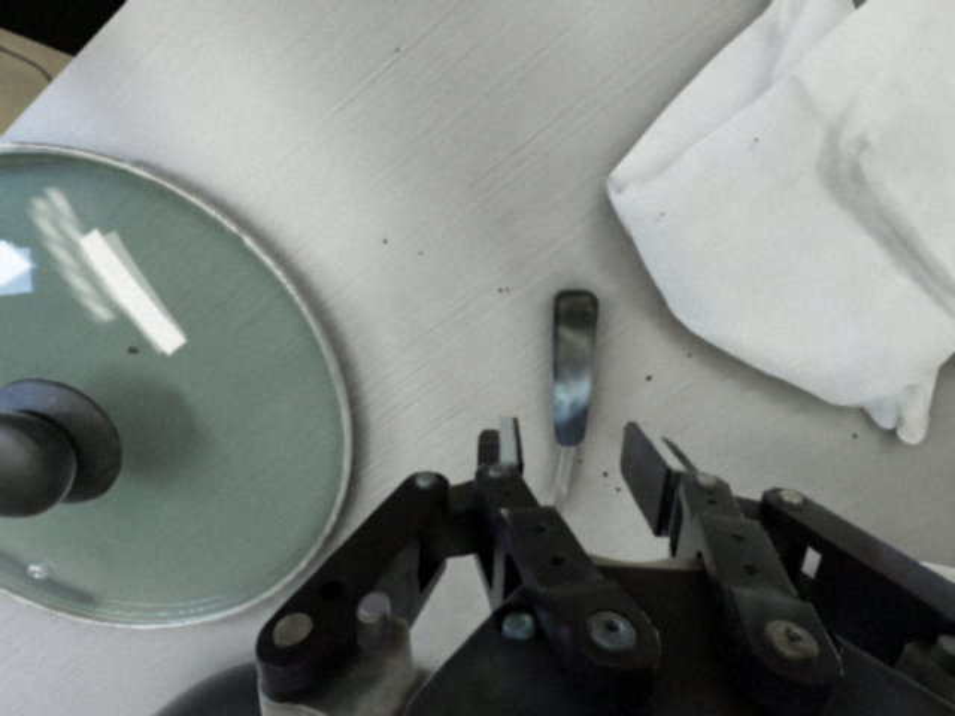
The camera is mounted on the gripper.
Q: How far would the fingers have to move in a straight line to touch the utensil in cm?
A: ~4.5 centimetres
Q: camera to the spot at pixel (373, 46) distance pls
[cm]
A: ~18.6 centimetres
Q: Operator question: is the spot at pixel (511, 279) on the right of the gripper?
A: no
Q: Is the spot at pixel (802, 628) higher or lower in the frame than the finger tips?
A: lower
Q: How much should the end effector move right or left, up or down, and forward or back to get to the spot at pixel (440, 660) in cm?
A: left by 5.6 centimetres, down by 17.7 centimetres, forward by 5.5 centimetres
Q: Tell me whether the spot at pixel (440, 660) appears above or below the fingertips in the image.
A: below
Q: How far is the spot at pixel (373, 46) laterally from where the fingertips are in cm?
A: left by 7.6 centimetres
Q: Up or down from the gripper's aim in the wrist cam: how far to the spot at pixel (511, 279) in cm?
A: up by 4.9 centimetres
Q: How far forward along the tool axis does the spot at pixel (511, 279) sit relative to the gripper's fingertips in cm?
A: ~6.0 centimetres
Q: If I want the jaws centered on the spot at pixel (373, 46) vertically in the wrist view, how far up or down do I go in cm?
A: up by 14.2 centimetres
